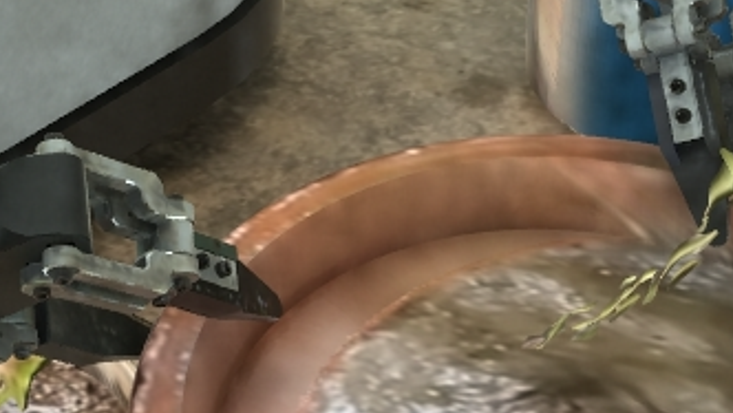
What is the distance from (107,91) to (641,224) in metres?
0.356

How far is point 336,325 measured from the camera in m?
0.578

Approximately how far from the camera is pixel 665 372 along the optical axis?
22.05 inches

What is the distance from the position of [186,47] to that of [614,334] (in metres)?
0.397

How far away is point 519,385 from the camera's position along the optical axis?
0.553 metres

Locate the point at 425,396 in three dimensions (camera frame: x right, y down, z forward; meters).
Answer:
(0.019, 0.062, 0.550)

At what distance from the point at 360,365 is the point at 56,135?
157mm

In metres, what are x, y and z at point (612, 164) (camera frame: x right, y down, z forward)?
(0.087, -0.015, 0.605)

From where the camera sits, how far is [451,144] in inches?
24.13

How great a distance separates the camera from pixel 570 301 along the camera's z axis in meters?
0.588

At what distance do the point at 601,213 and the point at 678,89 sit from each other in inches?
2.67

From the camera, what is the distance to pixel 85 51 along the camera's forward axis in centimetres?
84.3

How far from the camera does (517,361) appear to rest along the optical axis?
563 millimetres

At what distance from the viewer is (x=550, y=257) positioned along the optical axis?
60.6 centimetres

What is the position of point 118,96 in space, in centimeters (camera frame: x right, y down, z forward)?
(-12.9, -5.8, 87.2)

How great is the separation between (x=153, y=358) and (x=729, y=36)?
1.568ft

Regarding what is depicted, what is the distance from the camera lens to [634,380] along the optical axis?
556 mm

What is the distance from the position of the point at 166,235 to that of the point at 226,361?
0.296ft
